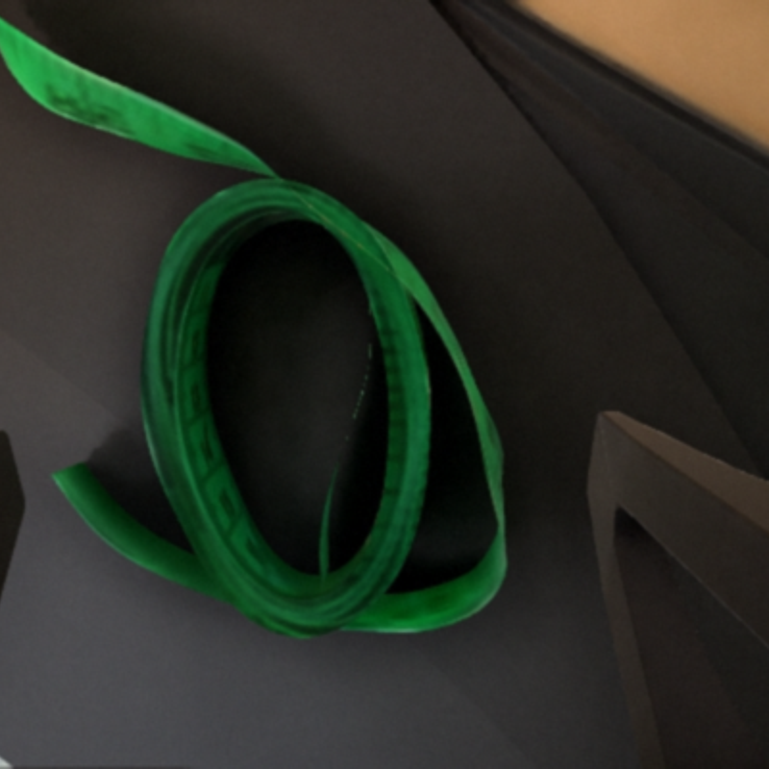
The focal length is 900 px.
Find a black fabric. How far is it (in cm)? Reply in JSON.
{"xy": [546, 87], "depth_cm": 17.0}
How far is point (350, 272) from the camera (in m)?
0.17
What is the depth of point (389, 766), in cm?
17.2
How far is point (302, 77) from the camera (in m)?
0.17
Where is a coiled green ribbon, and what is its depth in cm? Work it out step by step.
Pixel: (185, 416)
Edge pixels: (99, 536), (297, 182)
Span in the image = √((297 − 99)² + (536 − 182)²) = 406 px
Physical span ≈ 7.0 cm
Distance = focal length × physical span ÷ span in the image = 900 × 7.0 ÷ 406 = 15.5 cm
